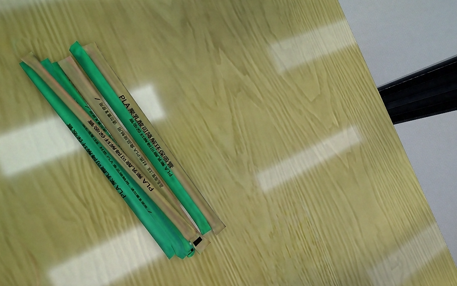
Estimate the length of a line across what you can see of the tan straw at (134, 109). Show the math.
Actual span ≈ 24.0 cm
Edges: (88, 44), (221, 230)
Apparent span = sqrt((221 - 88)^2 + (230 - 44)^2) = 229 px
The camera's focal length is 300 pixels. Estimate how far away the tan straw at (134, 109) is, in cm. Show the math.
Depth = focal length * actual span / apparent span = 300 * 24.0 / 229 = 31.4 cm
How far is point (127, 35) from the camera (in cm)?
32.6
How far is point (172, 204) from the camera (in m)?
0.312
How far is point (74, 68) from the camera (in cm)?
30.0
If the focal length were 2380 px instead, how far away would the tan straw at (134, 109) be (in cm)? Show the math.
Depth = focal length * actual span / apparent span = 2380 * 24.0 / 229 = 249.4 cm
